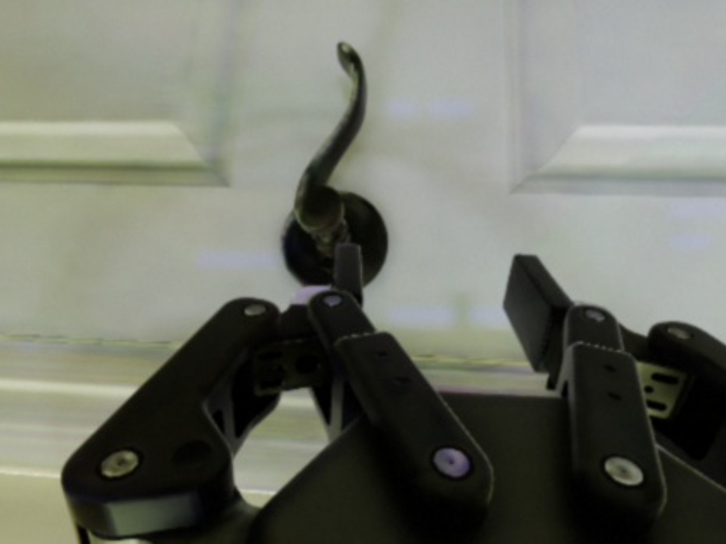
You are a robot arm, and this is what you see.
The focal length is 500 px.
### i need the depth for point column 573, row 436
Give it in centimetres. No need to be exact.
8

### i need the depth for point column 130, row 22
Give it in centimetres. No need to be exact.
36

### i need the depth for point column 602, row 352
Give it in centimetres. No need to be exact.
10

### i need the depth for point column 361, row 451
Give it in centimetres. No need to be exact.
8

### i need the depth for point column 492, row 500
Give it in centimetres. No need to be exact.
8

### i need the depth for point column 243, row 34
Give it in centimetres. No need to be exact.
36

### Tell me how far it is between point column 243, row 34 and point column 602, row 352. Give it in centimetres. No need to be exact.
34

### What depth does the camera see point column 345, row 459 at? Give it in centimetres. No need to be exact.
8

